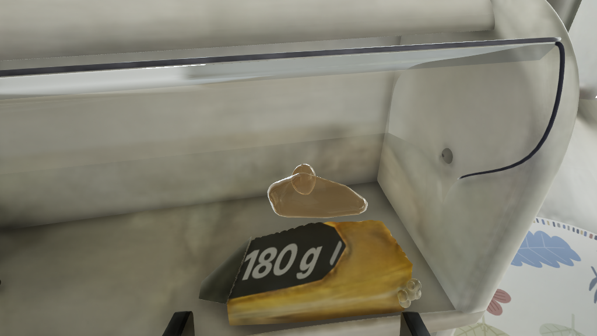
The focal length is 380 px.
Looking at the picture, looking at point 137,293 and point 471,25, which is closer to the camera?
point 471,25

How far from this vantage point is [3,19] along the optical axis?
121 millimetres

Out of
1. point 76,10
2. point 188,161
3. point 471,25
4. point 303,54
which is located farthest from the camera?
point 188,161

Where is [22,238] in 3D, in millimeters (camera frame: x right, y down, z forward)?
(-173, 44, 238)

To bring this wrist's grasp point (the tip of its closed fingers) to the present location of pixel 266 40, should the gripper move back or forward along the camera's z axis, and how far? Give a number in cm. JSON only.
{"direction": "back", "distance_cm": 3.9}

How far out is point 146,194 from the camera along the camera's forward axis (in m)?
0.253

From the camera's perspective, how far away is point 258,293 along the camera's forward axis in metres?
0.182

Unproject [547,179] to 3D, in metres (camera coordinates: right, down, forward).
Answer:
(0.096, 0.004, 0.147)

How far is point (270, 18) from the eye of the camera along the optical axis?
0.135 metres

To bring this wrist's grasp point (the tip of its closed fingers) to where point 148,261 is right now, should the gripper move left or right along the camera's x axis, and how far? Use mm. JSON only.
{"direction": "left", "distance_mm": 87}

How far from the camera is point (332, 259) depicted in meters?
0.188

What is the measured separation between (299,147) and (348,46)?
72 mm

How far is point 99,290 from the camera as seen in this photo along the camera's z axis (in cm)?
20.8

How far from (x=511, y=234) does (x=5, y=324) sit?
0.246 metres

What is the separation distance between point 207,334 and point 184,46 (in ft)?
0.451

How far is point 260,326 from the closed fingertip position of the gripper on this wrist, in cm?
3.0

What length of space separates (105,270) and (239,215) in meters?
0.086

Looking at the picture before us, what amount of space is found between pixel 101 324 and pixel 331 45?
193 millimetres

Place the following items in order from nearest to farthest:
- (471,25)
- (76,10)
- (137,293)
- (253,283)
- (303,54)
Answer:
(303,54) → (76,10) → (471,25) → (253,283) → (137,293)

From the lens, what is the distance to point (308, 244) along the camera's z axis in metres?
0.197

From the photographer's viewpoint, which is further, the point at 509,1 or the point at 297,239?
the point at 297,239

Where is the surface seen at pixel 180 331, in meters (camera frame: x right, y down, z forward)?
(-0.044, 0.062, 0.143)

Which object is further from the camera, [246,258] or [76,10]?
[246,258]

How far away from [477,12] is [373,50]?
0.072 metres

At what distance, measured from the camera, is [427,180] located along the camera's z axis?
21.6 cm

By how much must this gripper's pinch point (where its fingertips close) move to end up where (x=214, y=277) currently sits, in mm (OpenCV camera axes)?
(-42, -11, 20)

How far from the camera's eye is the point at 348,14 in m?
0.140
